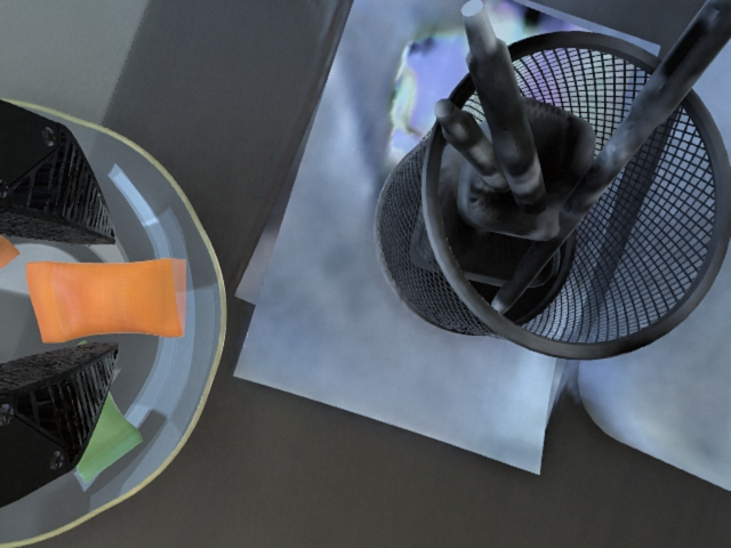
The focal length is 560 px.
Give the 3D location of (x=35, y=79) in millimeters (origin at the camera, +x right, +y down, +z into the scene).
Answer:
(-133, -78, 226)

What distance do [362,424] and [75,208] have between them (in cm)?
14.1

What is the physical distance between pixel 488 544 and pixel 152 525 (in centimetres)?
14.1

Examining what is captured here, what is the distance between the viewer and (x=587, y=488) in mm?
252

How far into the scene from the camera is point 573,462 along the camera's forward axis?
251 mm

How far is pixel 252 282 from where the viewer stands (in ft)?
0.77

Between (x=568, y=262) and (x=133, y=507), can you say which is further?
(x=568, y=262)

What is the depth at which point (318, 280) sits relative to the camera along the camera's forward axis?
9.28 inches

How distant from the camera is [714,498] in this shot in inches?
10.25

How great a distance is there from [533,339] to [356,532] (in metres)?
0.14

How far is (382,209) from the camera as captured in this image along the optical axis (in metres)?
0.23

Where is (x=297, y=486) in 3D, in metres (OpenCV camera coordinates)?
(-0.028, 0.089, 0.234)

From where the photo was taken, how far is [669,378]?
19.0 cm

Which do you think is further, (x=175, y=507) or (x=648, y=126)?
(x=175, y=507)

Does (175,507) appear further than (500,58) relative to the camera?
Yes

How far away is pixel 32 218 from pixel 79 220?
0.84 inches

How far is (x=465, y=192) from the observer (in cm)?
19.6

